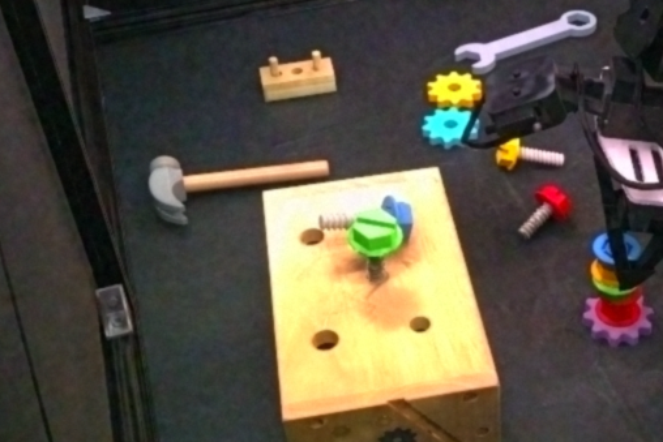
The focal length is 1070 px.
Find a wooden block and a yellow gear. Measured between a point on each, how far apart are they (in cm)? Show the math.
Wooden block: pixel (276, 88), depth ~ 104.4 cm
Yellow gear: pixel (440, 94), depth ~ 104.0 cm
Difference in the image plane ~ 16.1 cm
Depth difference = 104.4 - 104.0 = 0.4 cm
Total distance = sqrt(difference in the image plane**2 + depth difference**2) = sqrt(16.1**2 + 0.4**2) = 16.1 cm
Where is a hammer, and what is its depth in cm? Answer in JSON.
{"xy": [167, 172], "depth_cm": 93.6}
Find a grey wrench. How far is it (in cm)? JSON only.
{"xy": [524, 38], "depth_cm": 111.1}
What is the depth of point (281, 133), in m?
1.014
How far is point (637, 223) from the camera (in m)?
0.662
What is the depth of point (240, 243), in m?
0.902
